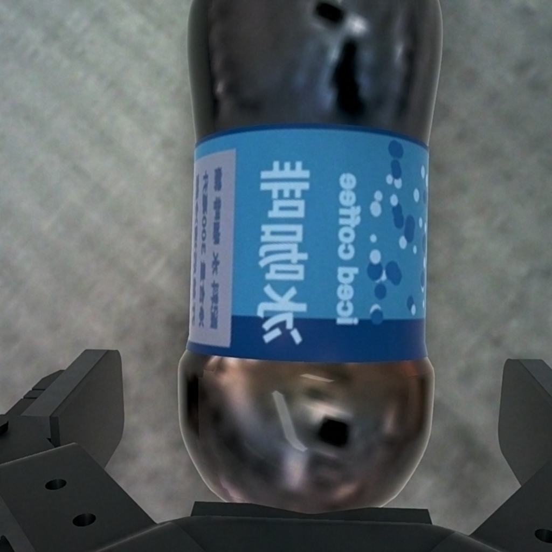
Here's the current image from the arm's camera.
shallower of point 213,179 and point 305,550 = point 305,550
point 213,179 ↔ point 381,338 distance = 1.8in
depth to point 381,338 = 4.8in
